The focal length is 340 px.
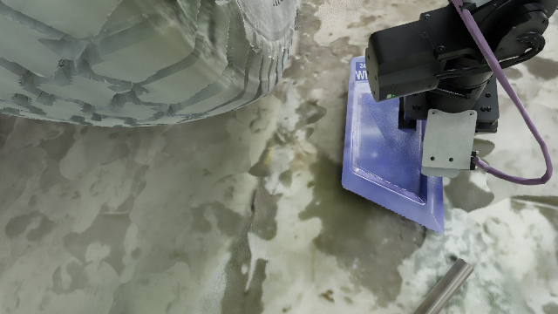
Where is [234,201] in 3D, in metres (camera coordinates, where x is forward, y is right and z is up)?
(0.544, -0.071, -0.071)

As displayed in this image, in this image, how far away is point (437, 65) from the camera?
32.0 centimetres

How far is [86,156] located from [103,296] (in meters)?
0.26

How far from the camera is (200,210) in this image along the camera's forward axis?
1.805ft

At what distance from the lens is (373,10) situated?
24.77 inches

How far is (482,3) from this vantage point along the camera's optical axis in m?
0.24

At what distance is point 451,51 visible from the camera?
0.973ft

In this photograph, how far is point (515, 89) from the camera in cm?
51.9

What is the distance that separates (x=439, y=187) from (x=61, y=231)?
0.61 m

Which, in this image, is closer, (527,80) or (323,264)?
(323,264)

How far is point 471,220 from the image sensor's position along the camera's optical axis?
1.522 ft

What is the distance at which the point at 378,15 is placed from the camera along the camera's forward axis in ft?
2.04

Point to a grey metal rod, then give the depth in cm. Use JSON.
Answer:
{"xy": [438, 295], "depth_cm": 41.9}

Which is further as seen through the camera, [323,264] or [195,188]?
[195,188]

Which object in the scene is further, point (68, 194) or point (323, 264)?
point (68, 194)

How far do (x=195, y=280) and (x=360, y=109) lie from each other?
14.41 inches

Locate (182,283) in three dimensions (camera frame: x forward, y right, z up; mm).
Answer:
(512, -144, -189)

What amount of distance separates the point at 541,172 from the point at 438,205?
15.4 centimetres
